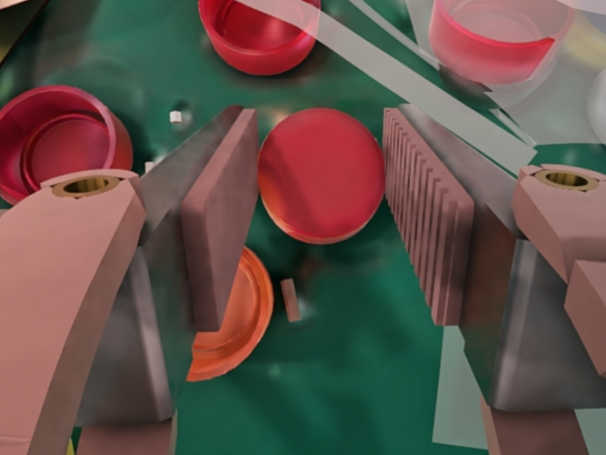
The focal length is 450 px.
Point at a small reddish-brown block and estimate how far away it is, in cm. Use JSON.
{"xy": [292, 299], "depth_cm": 11.5}
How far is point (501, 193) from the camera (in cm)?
5.6
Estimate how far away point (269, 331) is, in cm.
11.6
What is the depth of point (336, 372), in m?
0.115
